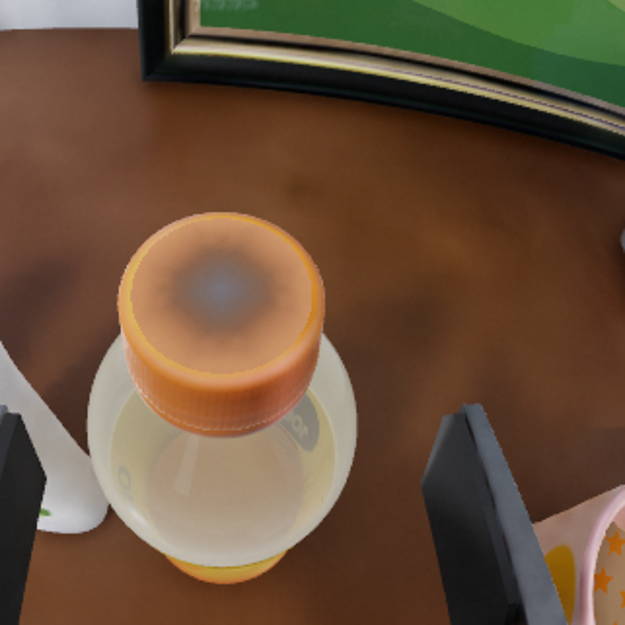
point (349, 8) distance from viewpoint ... 37.8 centimeters
point (256, 20) vs point (528, 590) depth delta ... 30.9 centimeters
point (526, 569)-point (577, 53) closer to camera ... point (526, 569)
point (429, 106) range from camera ... 42.3 centimeters
